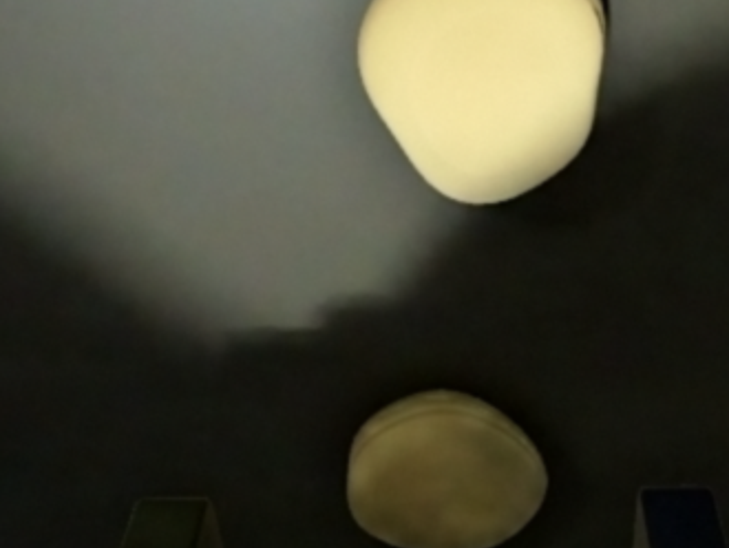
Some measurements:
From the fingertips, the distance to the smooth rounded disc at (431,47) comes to 2 inches.
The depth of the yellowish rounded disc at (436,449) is 4 inches.
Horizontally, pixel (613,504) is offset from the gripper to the right.
